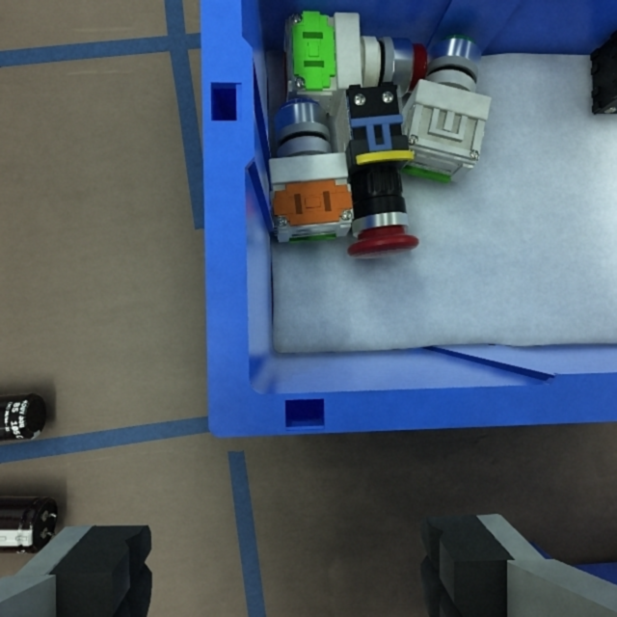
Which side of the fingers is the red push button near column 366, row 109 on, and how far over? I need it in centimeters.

I'd say 4 cm to the right.

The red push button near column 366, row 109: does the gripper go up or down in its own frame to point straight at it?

Go up.

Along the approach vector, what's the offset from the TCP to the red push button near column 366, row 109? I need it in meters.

0.12 m or so.

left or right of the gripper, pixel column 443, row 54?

Should be right.

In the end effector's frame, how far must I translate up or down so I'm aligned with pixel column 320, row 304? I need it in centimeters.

It's 5 cm up in the gripper's frame.

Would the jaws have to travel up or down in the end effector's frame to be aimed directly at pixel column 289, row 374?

Move the gripper up.

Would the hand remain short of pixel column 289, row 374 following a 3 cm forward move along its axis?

yes

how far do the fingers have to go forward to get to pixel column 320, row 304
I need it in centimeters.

It's 15 cm.

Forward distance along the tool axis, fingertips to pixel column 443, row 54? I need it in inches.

5 in ahead.

